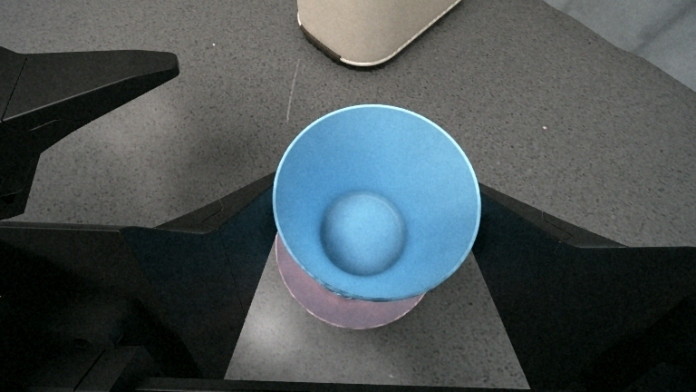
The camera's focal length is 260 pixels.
please estimate depth for the blue cup @ (x=383, y=225)
(Unit: inches) Number only.
6.6
What's the additional depth of the spot at (x=379, y=176) compared with the spot at (x=245, y=195), in inches? Number only.
2.8
What's the distance to the spot at (x=384, y=162) from the camera position, in inches? Number only.
5.5
What's the as-the-crow-flies distance from the blue cup @ (x=383, y=225) to the spot at (x=219, y=145), in inches? Number only.
7.9
The spot at (x=54, y=87) and the spot at (x=273, y=284): which is further from the camera?
spot at (x=273, y=284)
What distance separates the spot at (x=232, y=151) from the camera, in inches? Number only.
10.6
Camera-to-spot at (x=219, y=145) range, in inches? Number only.
10.7
Roughly how far is the spot at (x=379, y=176) from the spot at (x=54, y=87) in the actual scene, in inches? Number only.
5.4
